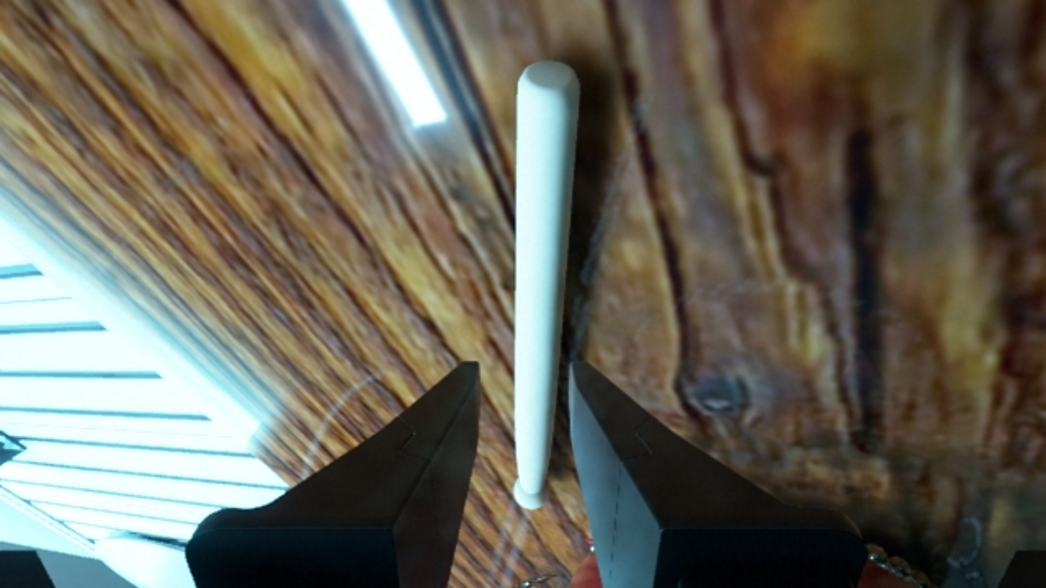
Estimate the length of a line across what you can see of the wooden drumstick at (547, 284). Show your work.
Physical size ≈ 1.4 cm
Edge pixels: (516, 284), (565, 285)
Size in pixels = sqrt((565 - 516)^2 + (285 - 284)^2) = 49 px
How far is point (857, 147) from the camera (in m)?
0.17
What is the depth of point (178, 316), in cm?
32.6
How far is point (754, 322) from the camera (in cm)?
22.4
